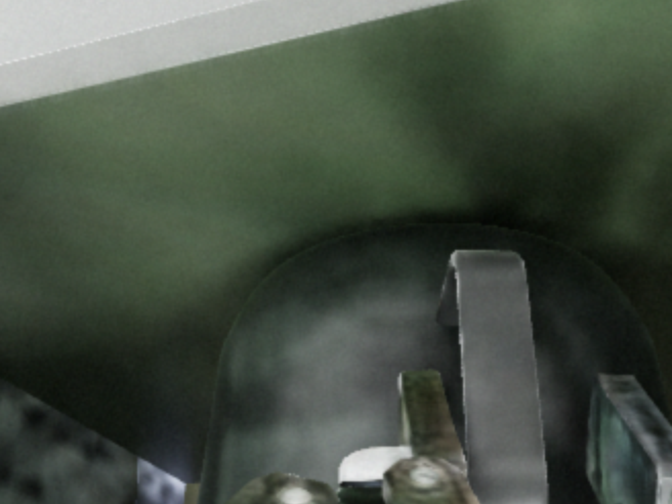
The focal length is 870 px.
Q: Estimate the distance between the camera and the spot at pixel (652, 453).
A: 13.3 cm
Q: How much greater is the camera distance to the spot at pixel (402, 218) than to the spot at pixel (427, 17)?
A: 5.7 cm
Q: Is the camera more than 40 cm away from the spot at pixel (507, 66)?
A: no
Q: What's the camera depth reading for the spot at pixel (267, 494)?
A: 11.6 cm
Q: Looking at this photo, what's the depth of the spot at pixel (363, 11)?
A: 15.5 cm
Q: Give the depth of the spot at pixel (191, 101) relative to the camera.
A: 17.3 cm
